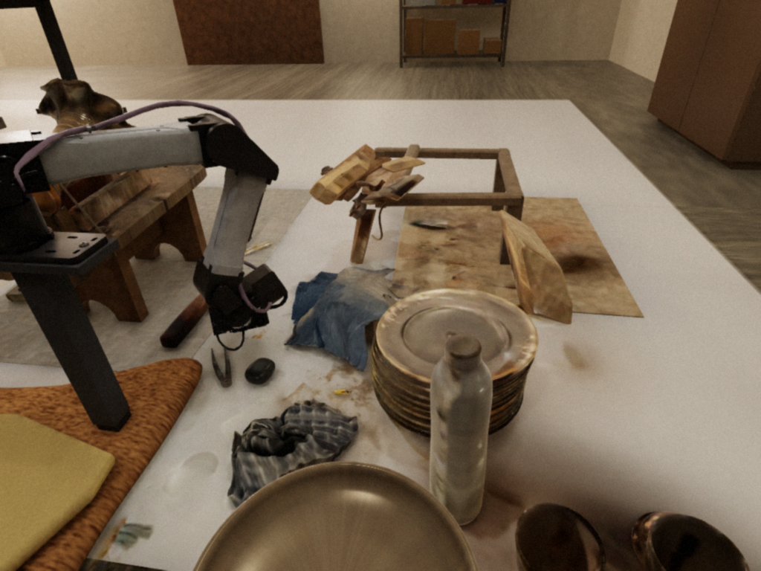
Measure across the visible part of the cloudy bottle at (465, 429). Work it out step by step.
Real size ≈ 7.5 cm
Opposite edges: (431, 429), (488, 429)
Apparent size = 488 - 431 = 57 px
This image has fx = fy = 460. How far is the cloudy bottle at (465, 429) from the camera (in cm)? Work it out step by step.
Depth = focal length * real size / apparent size = 460 * 7.5 / 57 = 60.5 cm
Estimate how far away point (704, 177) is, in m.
1.863
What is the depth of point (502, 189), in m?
1.590
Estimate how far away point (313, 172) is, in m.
2.038
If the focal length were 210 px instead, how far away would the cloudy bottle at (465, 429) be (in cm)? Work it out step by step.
Depth = focal length * real size / apparent size = 210 * 7.5 / 57 = 27.6 cm
